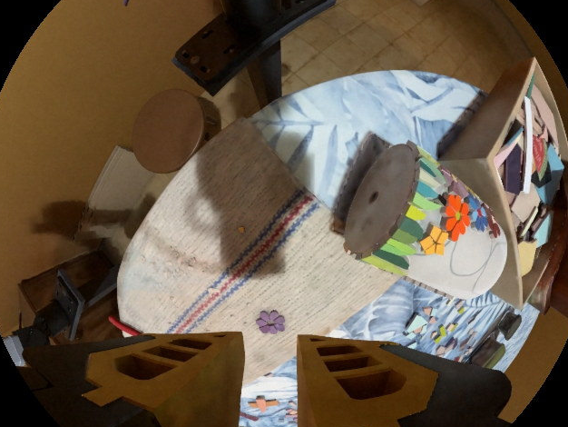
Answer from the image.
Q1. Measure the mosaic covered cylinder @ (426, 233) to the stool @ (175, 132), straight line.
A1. about 633 millimetres

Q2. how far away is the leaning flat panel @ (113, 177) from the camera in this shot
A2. about 755 millimetres

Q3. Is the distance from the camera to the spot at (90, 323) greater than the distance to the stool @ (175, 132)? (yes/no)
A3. yes

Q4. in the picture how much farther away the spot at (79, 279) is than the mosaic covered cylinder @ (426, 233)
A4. about 627 millimetres

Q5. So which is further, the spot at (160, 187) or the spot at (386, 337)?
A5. the spot at (160, 187)

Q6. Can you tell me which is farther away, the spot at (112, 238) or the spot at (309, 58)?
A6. the spot at (112, 238)

